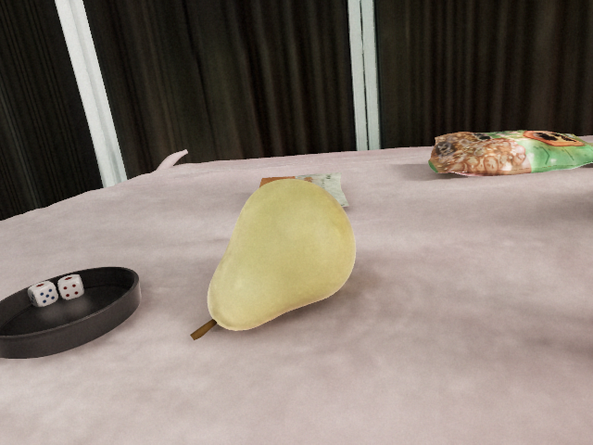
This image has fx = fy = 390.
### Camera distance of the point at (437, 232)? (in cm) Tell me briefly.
29.3 cm.

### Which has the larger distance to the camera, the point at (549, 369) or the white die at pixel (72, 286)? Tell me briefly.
The white die at pixel (72, 286) lies farther out.

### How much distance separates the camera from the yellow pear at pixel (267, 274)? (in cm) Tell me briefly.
19.3 cm, roughly.

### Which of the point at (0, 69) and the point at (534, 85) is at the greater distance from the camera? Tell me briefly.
the point at (0, 69)

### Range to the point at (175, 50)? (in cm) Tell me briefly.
83.8 cm from the camera.

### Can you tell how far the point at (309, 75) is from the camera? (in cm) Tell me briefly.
The point at (309, 75) sits about 75.4 cm away.

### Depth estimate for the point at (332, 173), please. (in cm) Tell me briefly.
Looks like 47.7 cm.

